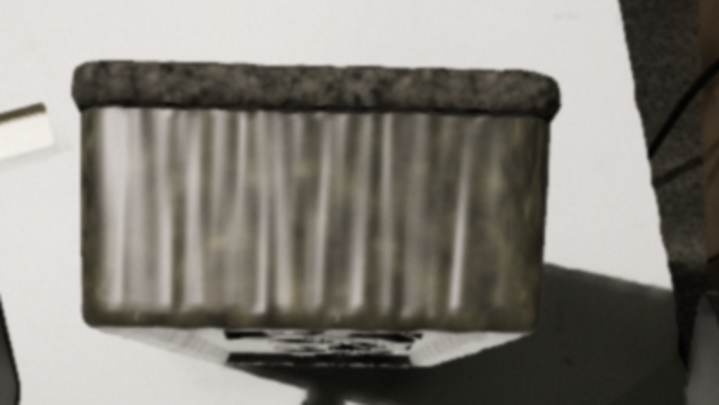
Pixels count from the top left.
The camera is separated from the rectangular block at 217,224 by 4.5 inches.
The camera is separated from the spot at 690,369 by 5.5 inches.
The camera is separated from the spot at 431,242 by 4.5 inches.
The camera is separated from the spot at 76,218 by 9.5 inches.
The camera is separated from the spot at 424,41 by 10.0 inches.
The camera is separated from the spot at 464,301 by 4.5 inches.
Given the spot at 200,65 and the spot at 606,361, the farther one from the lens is the spot at 606,361.
